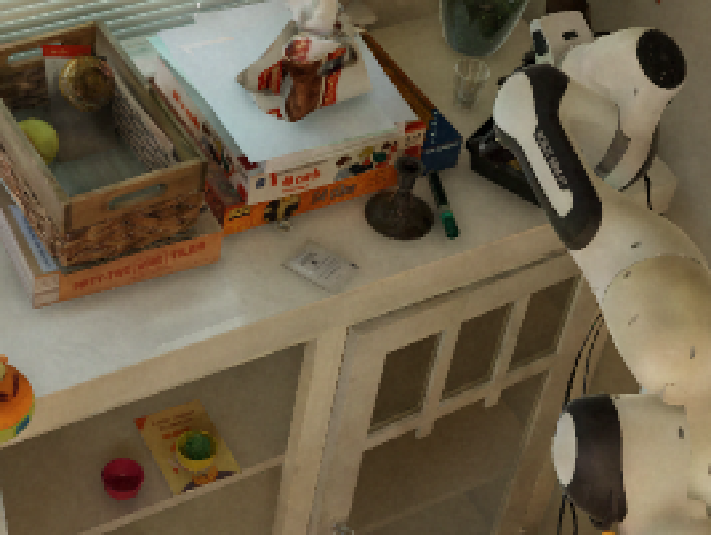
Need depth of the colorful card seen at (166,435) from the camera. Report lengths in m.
2.38 m.

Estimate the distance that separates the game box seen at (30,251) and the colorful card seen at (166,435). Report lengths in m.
0.49 m.

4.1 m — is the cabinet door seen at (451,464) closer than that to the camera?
Yep.

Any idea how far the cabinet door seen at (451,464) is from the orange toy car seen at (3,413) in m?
0.98 m.

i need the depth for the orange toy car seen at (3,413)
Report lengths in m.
1.82 m.

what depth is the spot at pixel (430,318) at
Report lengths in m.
2.27 m.

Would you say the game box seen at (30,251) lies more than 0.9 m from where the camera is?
Yep.

